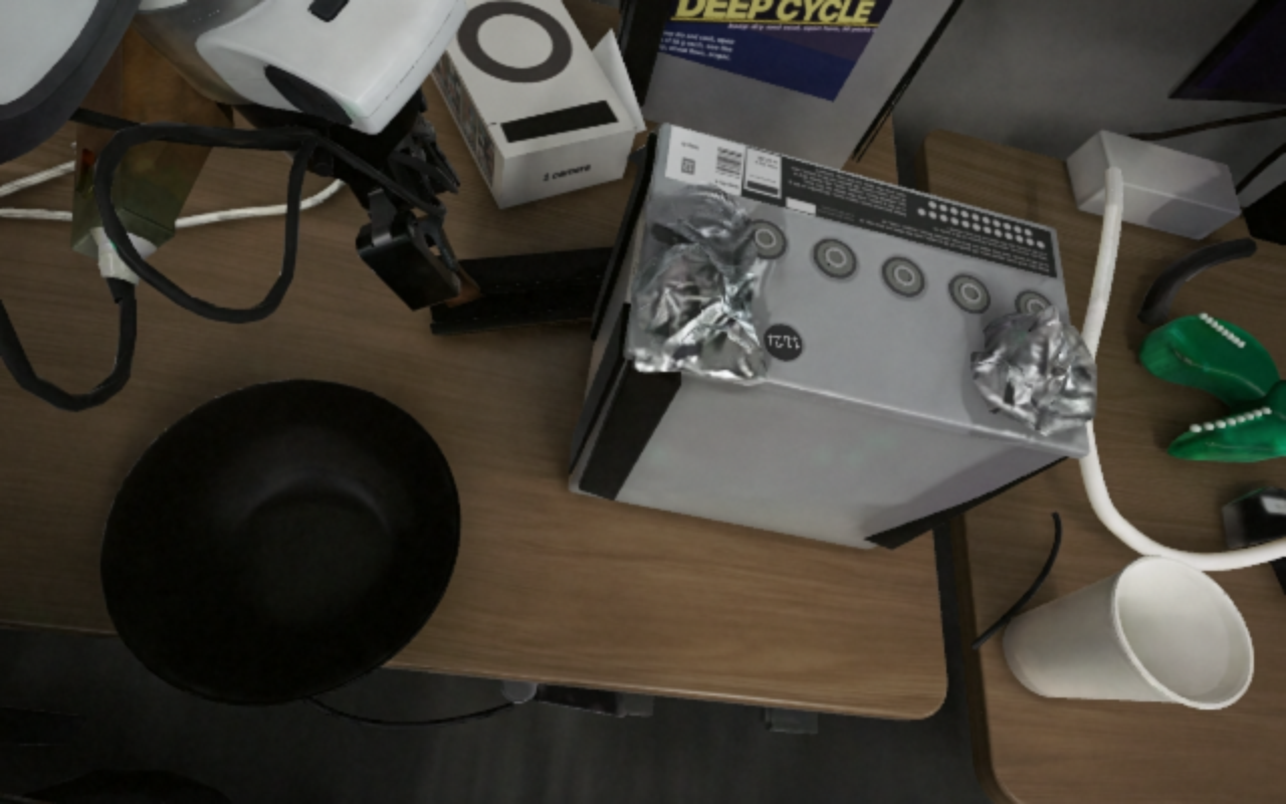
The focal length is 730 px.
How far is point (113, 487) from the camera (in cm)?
43.4
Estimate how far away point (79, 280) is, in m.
0.481
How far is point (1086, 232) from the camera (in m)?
0.720
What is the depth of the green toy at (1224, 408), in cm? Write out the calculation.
True size ≈ 13.1 cm
Edge pixels: (1196, 315), (1240, 462)
Size in the image = √((1240 − 1196)² + (462 − 315)²) = 153 px
Depth = focal length × true size ÷ size in the image = 730 × 13.1 ÷ 153 = 62.5 cm
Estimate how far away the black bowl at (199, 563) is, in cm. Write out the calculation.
True size ≈ 17.1 cm
Edge pixels: (280, 380), (280, 705)
Size in the image = 705 − 380 = 325 px
Depth = focal length × true size ÷ size in the image = 730 × 17.1 ÷ 325 = 38.4 cm
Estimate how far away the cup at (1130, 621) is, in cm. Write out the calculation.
True size ≈ 8.4 cm
Edge pixels: (1124, 699), (1135, 559)
Size in the image = √((1135 − 1124)² + (699 − 559)²) = 140 px
Depth = focal length × true size ÷ size in the image = 730 × 8.4 ÷ 140 = 43.8 cm
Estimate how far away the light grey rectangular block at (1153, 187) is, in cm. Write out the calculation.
True size ≈ 7.9 cm
Edge pixels: (1143, 226), (1164, 146)
Size in the image = √((1164 − 1143)² + (226 − 146)²) = 83 px
Depth = focal length × true size ÷ size in the image = 730 × 7.9 ÷ 83 = 69.5 cm
